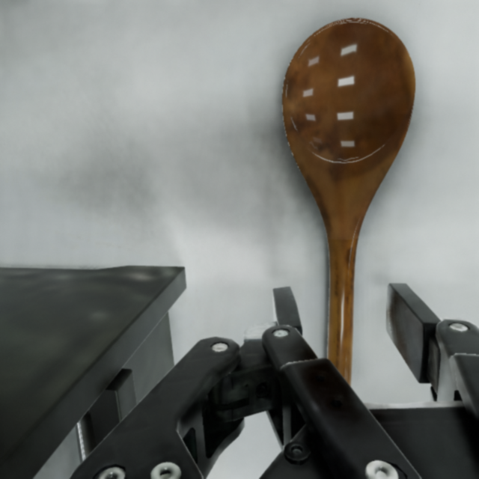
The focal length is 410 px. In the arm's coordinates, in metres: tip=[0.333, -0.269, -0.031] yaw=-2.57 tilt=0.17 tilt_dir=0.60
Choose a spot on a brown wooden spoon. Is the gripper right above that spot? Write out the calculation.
Brown wooden spoon: pixel (352, 87)
Spot straight below the gripper: (335, 293)
Error right in the image ≈ 0.005 m
Error up in the image ≈ 0.086 m
Image right, in the arm's axes = (cos(yaw), sin(yaw)) = (cos(-2.57), sin(-2.57)) = (-0.841, -0.541)
Image up, in the arm's axes = (-sin(yaw), cos(yaw)) = (0.541, -0.841)
Move = error right · image right + error up · image up = 0.005 · (-0.841, -0.541) + 0.086 · (0.541, -0.841) = (0.042, -0.075) m
Target = tip + move = (0.333, -0.269) + (0.042, -0.075) = (0.375, -0.344) m
Distance to move = √(0.042² + (-0.075)²) = 0.086 m
Lined up (within 0.02 m)? 0.086 ≥ 0.02, so no
